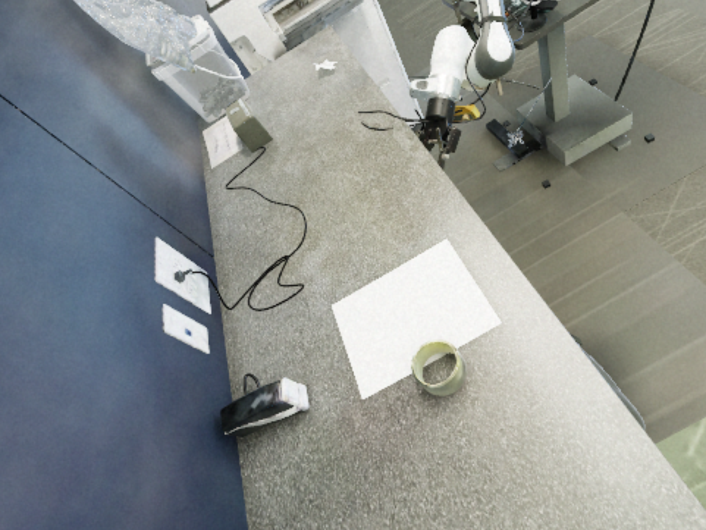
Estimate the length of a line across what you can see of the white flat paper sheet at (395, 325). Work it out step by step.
Actual span: about 28.0 cm
Edge pixels: (348, 353), (473, 281)
Span in the image = sqrt((473 - 348)^2 + (353 - 281)^2) = 144 px
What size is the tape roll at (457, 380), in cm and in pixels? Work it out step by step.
Actual span: about 9.4 cm
Edge pixels: (419, 346), (459, 387)
Span in the image = sqrt((459 - 419)^2 + (387 - 346)^2) = 57 px
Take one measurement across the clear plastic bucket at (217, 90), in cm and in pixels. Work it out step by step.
Actual span: about 21.3 cm
Edge pixels: (182, 98), (230, 60)
Span in the image = sqrt((230 - 182)^2 + (98 - 60)^2) = 61 px
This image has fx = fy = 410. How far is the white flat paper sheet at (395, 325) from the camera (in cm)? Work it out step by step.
Distance from the camera = focal length * actual span / span in the image = 410 * 28.0 / 144 = 79.7 cm
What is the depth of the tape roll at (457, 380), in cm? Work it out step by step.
Distance from the camera = focal length * actual span / span in the image = 410 * 9.4 / 57 = 67.6 cm
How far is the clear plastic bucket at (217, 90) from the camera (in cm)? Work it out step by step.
Distance from the camera = focal length * actual span / span in the image = 410 * 21.3 / 61 = 143.2 cm
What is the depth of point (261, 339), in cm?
89.3
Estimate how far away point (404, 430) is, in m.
0.681
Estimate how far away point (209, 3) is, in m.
1.671
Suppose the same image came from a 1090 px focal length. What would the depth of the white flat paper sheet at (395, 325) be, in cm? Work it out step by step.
Distance from the camera = focal length * actual span / span in the image = 1090 * 28.0 / 144 = 211.9 cm
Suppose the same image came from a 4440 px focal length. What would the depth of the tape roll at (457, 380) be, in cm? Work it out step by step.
Distance from the camera = focal length * actual span / span in the image = 4440 * 9.4 / 57 = 732.2 cm
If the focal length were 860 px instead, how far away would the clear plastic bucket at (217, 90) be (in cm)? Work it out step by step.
Distance from the camera = focal length * actual span / span in the image = 860 * 21.3 / 61 = 300.3 cm
